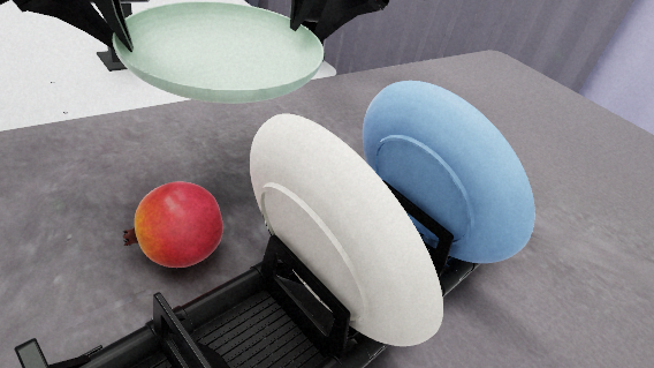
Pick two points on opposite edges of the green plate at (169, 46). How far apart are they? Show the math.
True size ≈ 20.1 cm
Edges: (112, 44), (322, 60)
Size in the image = √((322 - 112)² + (60 - 44)²) = 211 px
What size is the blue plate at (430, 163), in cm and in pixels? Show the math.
True size ≈ 18.5 cm
Edges: (381, 90), (523, 247)
Size in the image = √((523 - 381)² + (247 - 90)²) = 212 px
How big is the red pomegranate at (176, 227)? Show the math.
True size ≈ 7.6 cm
Edges: (157, 262), (200, 185)
Size in the image = √((200 - 157)² + (262 - 185)²) = 88 px
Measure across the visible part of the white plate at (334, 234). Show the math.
True size ≈ 17.9 cm
Edges: (259, 130), (436, 333)
Size in the image = √((436 - 259)² + (333 - 130)²) = 269 px
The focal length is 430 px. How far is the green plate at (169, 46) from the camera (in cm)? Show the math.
Depth = focal length × true size / size in the image = 430 × 20.1 / 211 = 41.0 cm
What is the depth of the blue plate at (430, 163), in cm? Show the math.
Depth = focal length × true size / size in the image = 430 × 18.5 / 212 = 37.5 cm
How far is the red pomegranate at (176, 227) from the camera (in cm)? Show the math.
Depth = focal length × true size / size in the image = 430 × 7.6 / 88 = 37.1 cm
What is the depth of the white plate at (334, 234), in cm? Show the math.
Depth = focal length × true size / size in the image = 430 × 17.9 / 269 = 28.6 cm
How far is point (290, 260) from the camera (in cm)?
34.3
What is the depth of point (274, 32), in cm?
50.6
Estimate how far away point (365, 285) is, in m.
0.269
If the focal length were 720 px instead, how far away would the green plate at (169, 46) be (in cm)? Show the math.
Depth = focal length × true size / size in the image = 720 × 20.1 / 211 = 68.6 cm
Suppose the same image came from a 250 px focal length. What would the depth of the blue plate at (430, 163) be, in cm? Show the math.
Depth = focal length × true size / size in the image = 250 × 18.5 / 212 = 21.8 cm
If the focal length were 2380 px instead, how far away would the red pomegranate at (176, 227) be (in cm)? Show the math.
Depth = focal length × true size / size in the image = 2380 × 7.6 / 88 = 205.5 cm
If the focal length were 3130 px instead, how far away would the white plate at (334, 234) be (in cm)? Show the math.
Depth = focal length × true size / size in the image = 3130 × 17.9 / 269 = 208.3 cm
